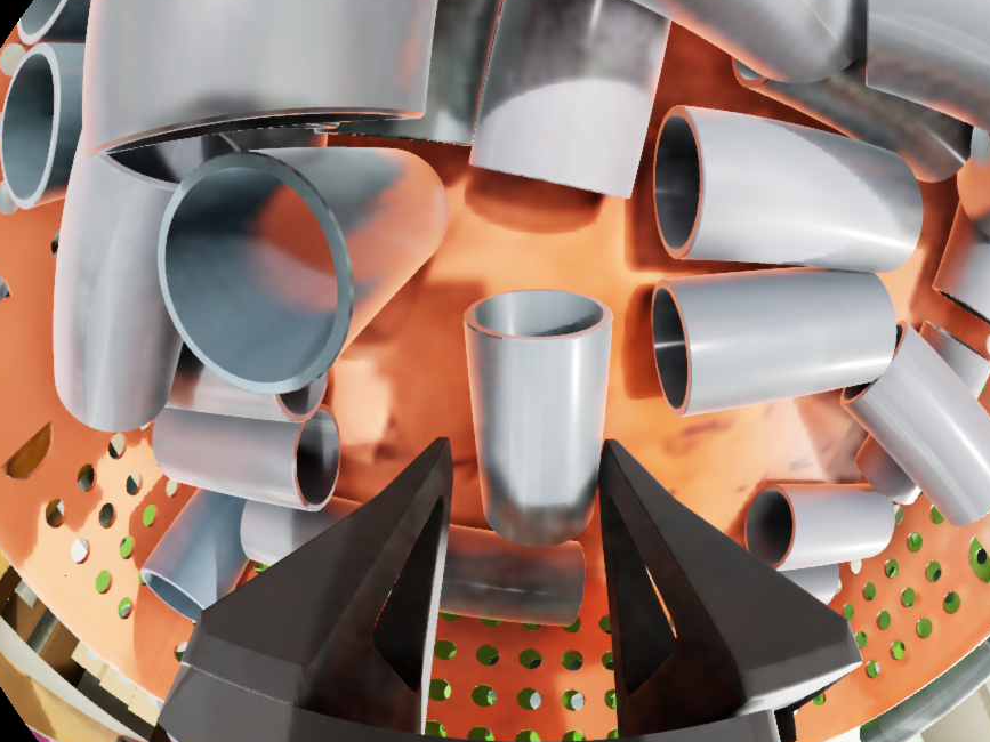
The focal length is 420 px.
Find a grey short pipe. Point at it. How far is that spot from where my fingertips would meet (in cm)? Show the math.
Where the fingertips would meet: at (526, 456), depth ≈ 10.9 cm
Grey short pipe: at (558, 362), depth ≈ 7.5 cm
Forward = object depth - fingertip depth = 7.5 - 10.9 = -3.4 cm
Right of the fingertips ≈ 0.5 cm
Down from the fingertips ≈ -2.4 cm
Distance = √(forward² + right² + down²) = √((-3.4)² + 0.5² + (-2.4)²) = 4.2 cm
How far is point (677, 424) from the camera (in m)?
0.12
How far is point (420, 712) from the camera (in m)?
0.07
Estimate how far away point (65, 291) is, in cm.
3.7
